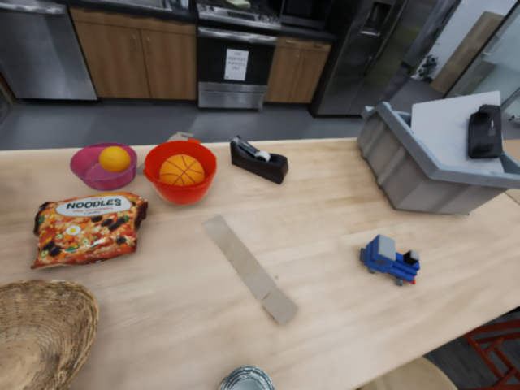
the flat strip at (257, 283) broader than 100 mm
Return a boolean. false
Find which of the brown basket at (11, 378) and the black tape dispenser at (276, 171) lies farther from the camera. black tape dispenser
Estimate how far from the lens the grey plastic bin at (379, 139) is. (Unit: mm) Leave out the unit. 674
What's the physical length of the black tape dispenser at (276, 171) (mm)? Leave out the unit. 157
